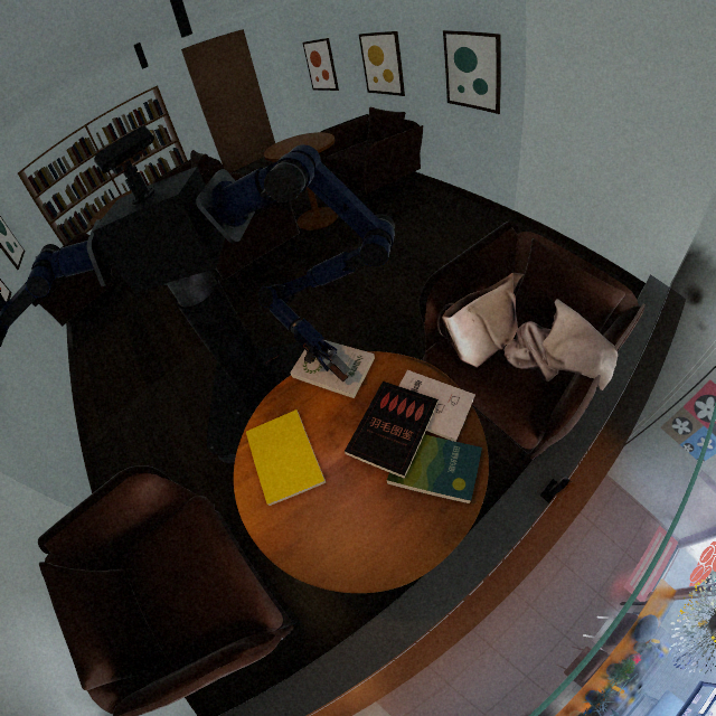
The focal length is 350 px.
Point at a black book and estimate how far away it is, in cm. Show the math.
Location: (403, 427)
Edges: (364, 415), (421, 440)
Apparent span = sqrt((421 - 364)^2 + (440 - 415)^2) = 62 px
True span ≈ 16.5 cm
Distance = focal length * true span / apparent span = 350 * 16.5 / 62 = 93.1 cm
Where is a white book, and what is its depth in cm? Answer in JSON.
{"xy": [452, 413], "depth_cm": 91.7}
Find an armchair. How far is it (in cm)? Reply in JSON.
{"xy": [227, 597], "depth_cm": 96.9}
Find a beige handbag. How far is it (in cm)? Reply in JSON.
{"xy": [468, 328], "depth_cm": 132.5}
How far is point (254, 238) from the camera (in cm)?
228.5
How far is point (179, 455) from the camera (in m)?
1.79
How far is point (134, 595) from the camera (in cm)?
96.5
